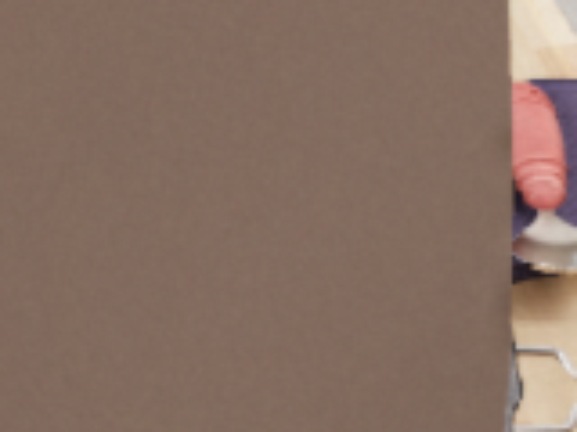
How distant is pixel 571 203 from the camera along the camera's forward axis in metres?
0.914

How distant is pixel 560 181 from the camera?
910 millimetres

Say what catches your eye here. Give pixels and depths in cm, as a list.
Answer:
- spoon (564, 253): 88.6 cm

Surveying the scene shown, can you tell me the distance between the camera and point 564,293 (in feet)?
2.916

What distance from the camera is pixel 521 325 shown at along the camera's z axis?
2.869 feet
